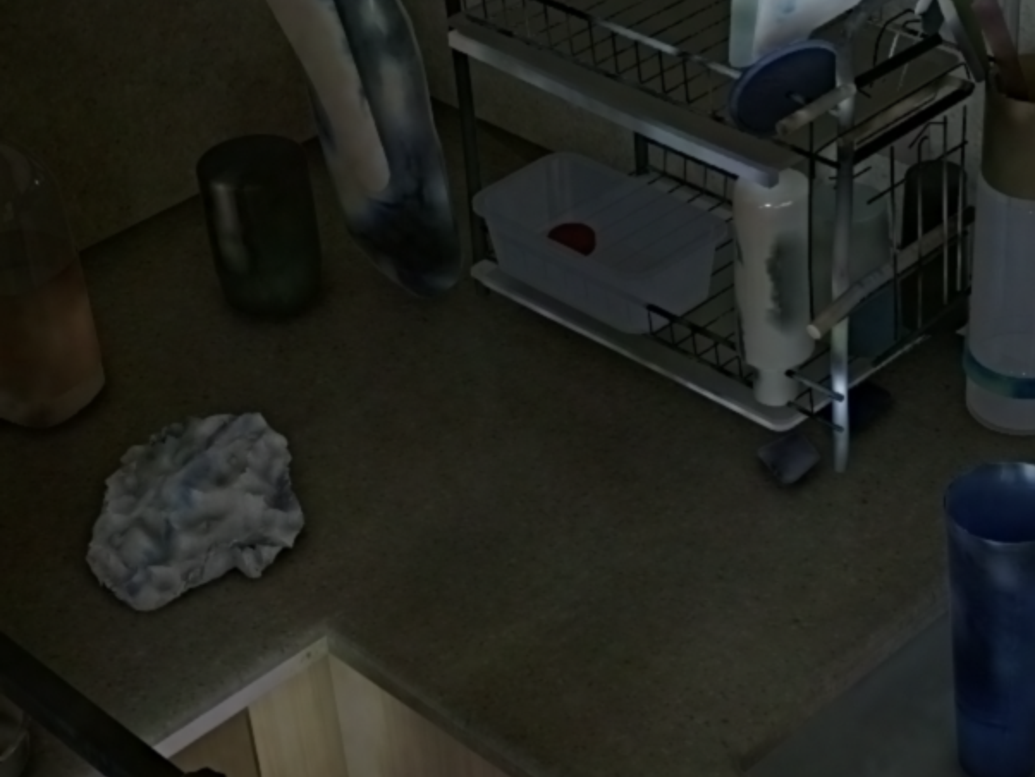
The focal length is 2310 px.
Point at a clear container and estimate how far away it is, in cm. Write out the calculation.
Position in the image: (652, 238)
Edges: (482, 189), (708, 290)
Size in the image = sqrt((708 - 482)^2 + (290 - 189)^2) = 248 px
True size: about 22.8 cm
Distance = focal length * true size / size in the image = 2310 * 22.8 / 248 = 212.4 cm
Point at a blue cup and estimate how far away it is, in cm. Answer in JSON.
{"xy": [1015, 655], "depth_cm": 167.7}
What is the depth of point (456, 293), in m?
2.141
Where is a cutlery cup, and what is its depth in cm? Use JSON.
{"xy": [1013, 136], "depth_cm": 177.5}
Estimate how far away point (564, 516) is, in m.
1.858
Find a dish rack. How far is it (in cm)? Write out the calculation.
Position in the image: (667, 81)
Edges: (445, 3), (960, 255)
Size in the image = sqrt((960 - 445)^2 + (255 - 3)^2) = 573 px
True size: about 49.3 cm
Distance = focal length * true size / size in the image = 2310 * 49.3 / 573 = 198.7 cm
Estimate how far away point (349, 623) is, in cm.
176.2
